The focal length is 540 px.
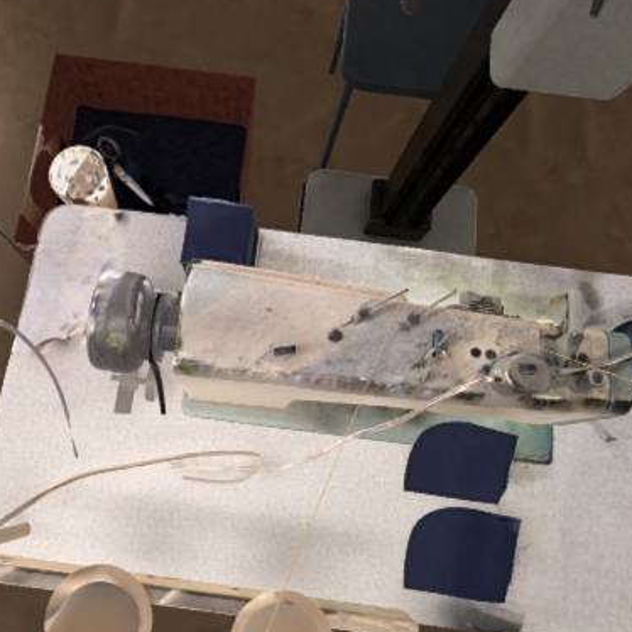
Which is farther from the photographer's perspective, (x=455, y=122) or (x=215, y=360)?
(x=455, y=122)

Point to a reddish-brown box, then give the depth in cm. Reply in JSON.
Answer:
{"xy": [176, 100], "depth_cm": 102.7}

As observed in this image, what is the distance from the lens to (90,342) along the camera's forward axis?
524 millimetres

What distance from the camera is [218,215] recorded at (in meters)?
0.73

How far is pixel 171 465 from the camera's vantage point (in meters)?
0.71

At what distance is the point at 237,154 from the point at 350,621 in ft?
2.78

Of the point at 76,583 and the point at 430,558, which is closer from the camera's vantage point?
the point at 76,583

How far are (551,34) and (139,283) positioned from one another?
1.759 ft

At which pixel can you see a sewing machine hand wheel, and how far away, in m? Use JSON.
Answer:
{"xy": [119, 294], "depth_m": 0.531}

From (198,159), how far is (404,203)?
502 millimetres

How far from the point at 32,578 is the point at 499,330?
1.587 feet

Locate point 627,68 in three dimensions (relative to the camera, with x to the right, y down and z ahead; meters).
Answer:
(0.354, -0.288, 0.713)

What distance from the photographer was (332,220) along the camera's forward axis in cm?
149.2

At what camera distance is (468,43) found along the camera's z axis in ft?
3.14

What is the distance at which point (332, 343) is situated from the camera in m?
0.54

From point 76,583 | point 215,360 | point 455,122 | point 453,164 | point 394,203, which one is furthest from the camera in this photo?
point 394,203

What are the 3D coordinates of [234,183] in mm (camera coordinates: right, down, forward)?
(-170, -253, 1046)

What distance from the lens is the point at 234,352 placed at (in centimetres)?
52.4

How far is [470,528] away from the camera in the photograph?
2.504 ft
